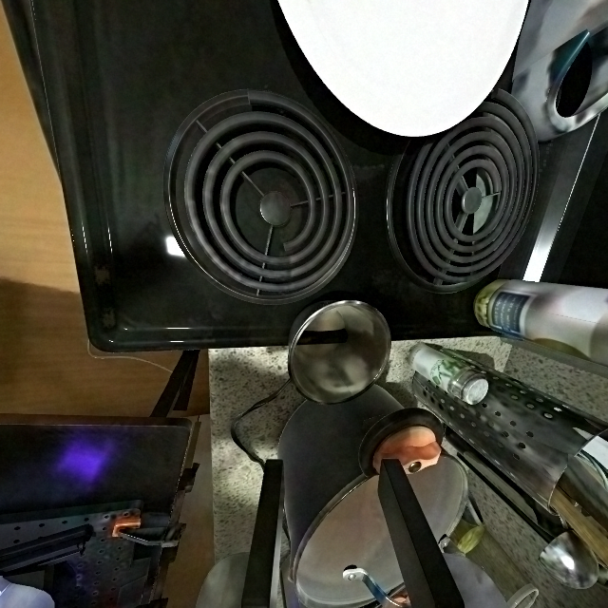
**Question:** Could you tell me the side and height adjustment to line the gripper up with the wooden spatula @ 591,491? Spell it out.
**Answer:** Twenty-four centimetres to the right / eleven centimetres down.

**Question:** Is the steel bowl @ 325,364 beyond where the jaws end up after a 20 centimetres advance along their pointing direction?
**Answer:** No.

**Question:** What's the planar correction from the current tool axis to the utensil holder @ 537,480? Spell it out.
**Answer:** Twenty-four centimetres to the right / fourteen centimetres down.

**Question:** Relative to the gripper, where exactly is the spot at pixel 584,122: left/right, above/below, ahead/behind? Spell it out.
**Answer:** Thirty-one centimetres to the right / twenty-four centimetres up / twenty-one centimetres forward.

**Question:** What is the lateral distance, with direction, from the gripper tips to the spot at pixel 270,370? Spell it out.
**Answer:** Six centimetres to the left.

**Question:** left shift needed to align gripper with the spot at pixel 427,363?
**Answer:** No.

